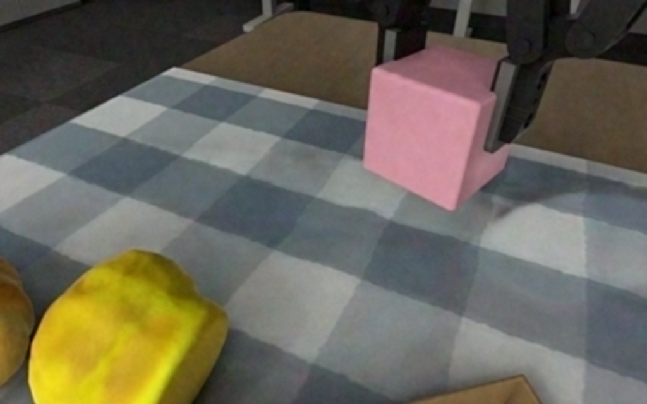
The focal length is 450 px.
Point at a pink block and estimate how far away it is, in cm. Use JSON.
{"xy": [414, 92], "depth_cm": 17.3}
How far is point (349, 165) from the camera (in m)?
0.316
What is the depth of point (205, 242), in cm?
25.3
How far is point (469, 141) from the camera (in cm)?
16.7
